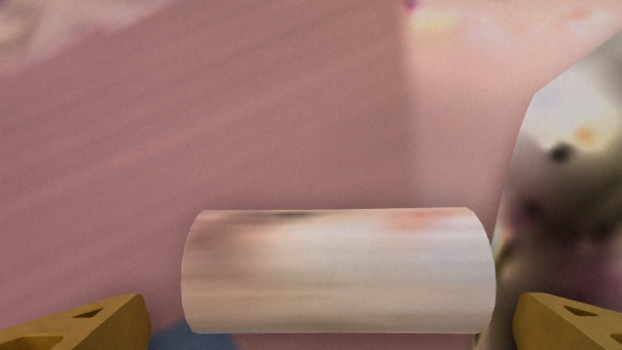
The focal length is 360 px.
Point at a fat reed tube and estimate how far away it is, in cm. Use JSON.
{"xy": [390, 250], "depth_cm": 7.8}
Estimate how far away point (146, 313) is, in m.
0.095
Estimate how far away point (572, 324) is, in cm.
7.3
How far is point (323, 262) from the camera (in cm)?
7.8
